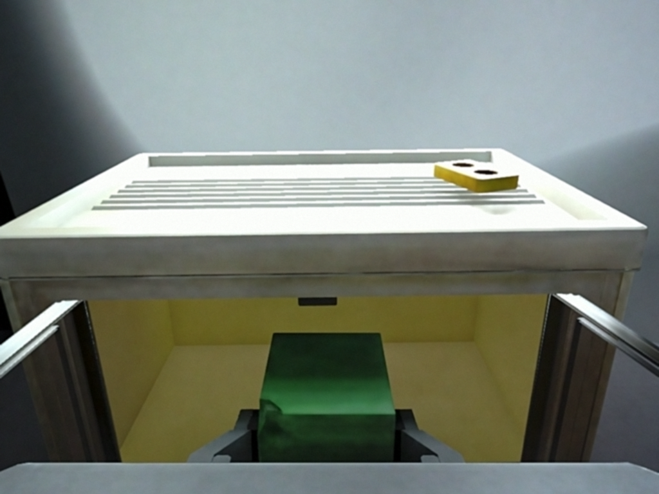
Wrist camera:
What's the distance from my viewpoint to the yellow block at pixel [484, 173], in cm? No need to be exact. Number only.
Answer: 27
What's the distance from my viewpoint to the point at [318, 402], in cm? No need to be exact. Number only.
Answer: 17
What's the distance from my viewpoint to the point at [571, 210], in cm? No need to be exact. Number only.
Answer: 24
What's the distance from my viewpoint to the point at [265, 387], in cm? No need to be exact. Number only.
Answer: 18
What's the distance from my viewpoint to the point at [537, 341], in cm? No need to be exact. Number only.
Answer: 29
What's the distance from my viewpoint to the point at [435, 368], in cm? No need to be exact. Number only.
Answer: 38
